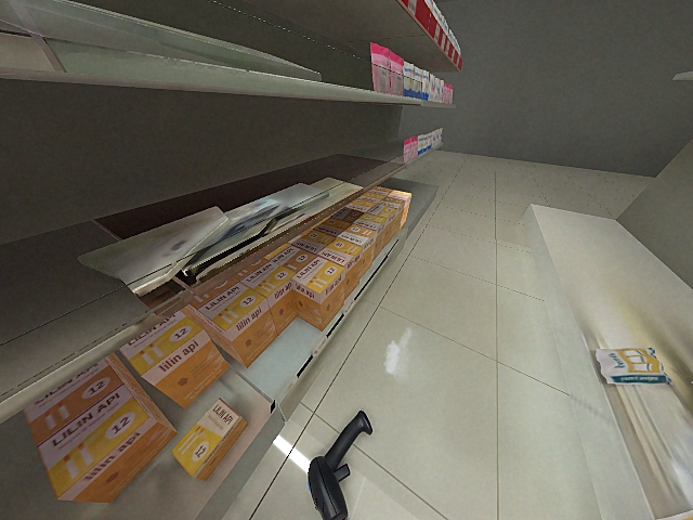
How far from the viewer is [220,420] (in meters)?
0.345

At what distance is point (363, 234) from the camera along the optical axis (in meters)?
0.671

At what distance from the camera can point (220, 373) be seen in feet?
1.469

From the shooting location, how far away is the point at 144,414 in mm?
316

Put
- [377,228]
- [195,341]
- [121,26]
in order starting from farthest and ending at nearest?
[377,228] → [195,341] → [121,26]

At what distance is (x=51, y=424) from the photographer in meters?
0.302

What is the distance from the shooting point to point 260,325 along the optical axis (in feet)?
1.485

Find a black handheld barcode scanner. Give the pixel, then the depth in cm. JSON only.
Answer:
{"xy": [322, 493], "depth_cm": 35.5}

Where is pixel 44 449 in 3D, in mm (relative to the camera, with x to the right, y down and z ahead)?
(-423, 265, 281)

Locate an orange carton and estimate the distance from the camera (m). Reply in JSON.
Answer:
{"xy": [324, 302], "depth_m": 0.492}

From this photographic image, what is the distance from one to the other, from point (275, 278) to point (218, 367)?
0.223 m

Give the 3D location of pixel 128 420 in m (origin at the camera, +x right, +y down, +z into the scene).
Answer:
(-0.336, 0.248, 0.309)

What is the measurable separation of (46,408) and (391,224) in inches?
36.89

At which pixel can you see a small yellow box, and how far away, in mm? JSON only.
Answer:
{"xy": [204, 459], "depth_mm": 307}

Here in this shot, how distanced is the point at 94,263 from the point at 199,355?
9.09 inches

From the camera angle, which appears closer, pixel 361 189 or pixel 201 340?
pixel 201 340

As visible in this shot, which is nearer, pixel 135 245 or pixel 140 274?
pixel 140 274

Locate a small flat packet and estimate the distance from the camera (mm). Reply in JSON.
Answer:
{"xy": [614, 367], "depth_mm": 494}

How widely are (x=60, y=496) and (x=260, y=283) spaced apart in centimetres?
36.1

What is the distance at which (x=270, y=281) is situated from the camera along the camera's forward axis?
0.479 metres

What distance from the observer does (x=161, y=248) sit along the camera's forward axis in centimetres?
27.2
